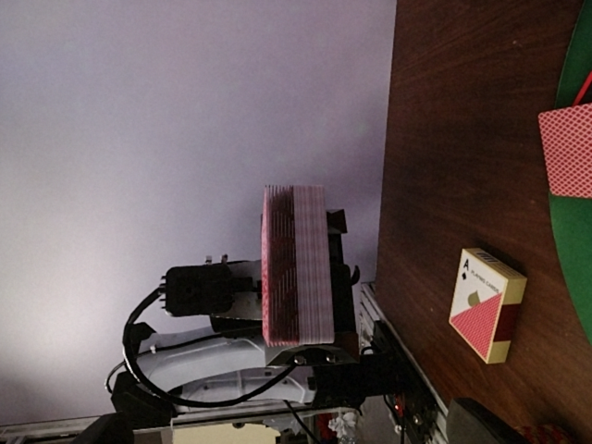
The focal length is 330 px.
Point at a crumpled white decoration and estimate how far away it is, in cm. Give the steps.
Position in the image: (345, 428)
Edges: (329, 424), (354, 425)
Size in pixels = sqrt((354 - 329)**2 + (425 - 424)**2) = 25 px
Physical size ~ 6.1 cm
Depth = focal length * physical size / size in pixels = 330 * 6.1 / 25 = 80.5 cm
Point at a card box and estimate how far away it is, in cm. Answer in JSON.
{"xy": [492, 327], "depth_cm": 30.6}
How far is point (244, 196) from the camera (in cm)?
65.5
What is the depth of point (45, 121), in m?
0.574
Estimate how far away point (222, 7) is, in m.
0.559
